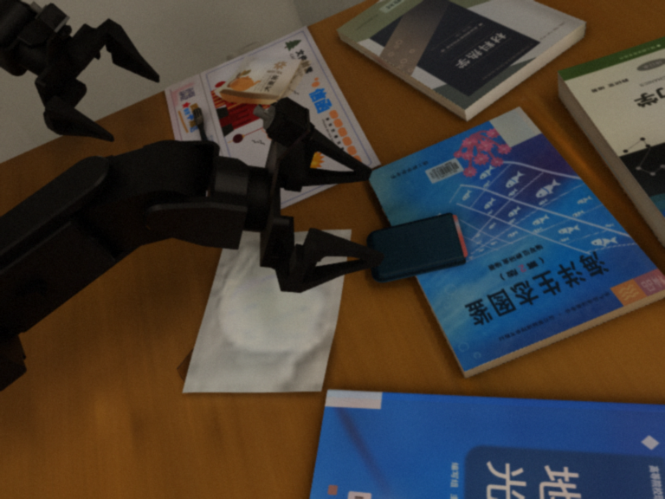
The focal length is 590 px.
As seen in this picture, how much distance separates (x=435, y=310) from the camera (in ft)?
1.763

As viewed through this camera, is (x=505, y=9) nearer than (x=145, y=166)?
No

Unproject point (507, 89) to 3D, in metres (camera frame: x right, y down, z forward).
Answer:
(0.204, -0.186, 0.693)

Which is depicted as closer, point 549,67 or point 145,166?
point 145,166

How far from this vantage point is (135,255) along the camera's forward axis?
0.702 m

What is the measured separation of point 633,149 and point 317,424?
388mm

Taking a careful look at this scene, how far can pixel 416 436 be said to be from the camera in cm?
47.8

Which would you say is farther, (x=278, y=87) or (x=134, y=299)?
(x=278, y=87)

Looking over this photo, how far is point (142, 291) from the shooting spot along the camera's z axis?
0.666m

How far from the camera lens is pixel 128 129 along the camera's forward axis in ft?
2.800

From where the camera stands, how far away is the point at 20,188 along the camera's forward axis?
83.9 centimetres

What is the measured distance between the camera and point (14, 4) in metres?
0.718

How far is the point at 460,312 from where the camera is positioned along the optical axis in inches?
20.87

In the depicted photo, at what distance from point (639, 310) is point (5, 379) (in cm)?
52.5

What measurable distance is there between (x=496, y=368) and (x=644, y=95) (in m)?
0.318

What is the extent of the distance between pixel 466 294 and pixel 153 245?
0.374 meters

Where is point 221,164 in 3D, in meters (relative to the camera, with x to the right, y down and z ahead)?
(-0.091, -0.069, 0.485)
